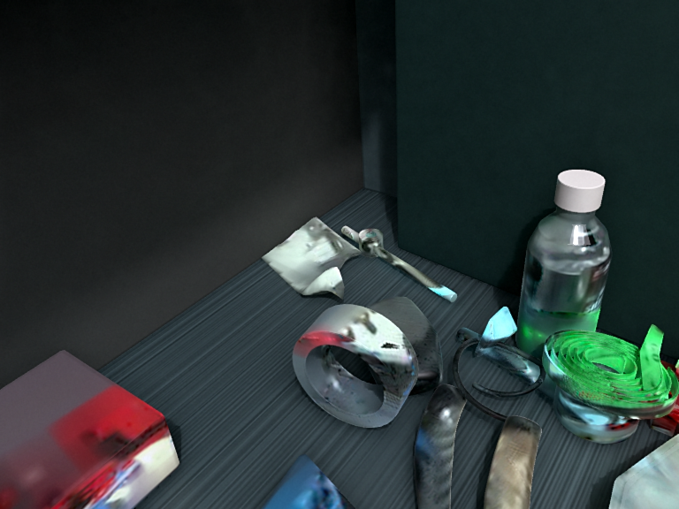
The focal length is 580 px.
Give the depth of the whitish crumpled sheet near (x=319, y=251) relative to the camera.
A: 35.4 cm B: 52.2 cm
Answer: B
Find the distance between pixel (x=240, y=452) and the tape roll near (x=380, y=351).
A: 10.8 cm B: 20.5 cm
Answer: A
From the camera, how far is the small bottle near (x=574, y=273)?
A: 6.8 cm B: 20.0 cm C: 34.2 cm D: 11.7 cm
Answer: C
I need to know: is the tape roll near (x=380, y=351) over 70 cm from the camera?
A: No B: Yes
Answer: A
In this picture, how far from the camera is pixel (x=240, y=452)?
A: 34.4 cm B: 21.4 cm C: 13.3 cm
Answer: A
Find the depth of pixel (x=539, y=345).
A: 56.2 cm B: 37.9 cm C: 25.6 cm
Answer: B
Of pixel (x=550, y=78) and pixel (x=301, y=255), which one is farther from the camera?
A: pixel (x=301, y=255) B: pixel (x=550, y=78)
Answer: A
